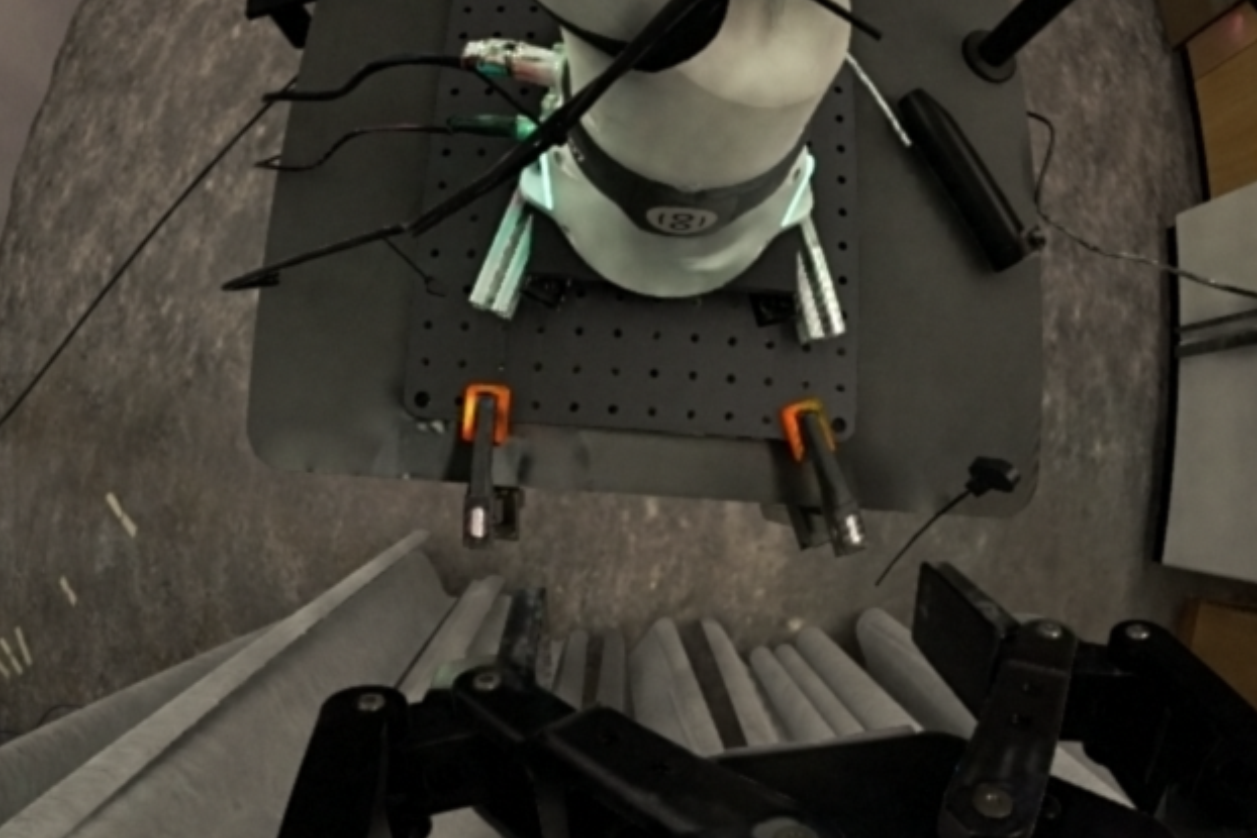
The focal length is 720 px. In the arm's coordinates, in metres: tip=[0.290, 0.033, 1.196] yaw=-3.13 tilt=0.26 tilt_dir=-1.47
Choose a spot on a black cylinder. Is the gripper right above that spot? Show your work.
Black cylinder: at (993, 237)
Where the gripper would land: (623, 487)
Error right in the picture ≈ 0.258 m
Error up in the picture ≈ 0.189 m
Picture right, in the arm's axes = (cos(yaw), sin(yaw)) = (cos(-3.13), sin(-3.13)) = (-1.000, -0.012)
Picture up, in the arm's axes = (-sin(yaw), cos(yaw)) = (0.012, -1.000)
Move = error right × picture right + error up × picture up = 0.258 × (-1.000, -0.012) + 0.189 × (0.012, -1.000) = (-0.256, -0.192) m
New position = tip + move = (0.290, 0.033) + (-0.256, -0.192) = (0.034, -0.159) m
Distance to move = √((-0.256)² + (-0.192)²) = 0.320 m
Lined up (within 0.02 m)? 0.320 ≥ 0.02, so no
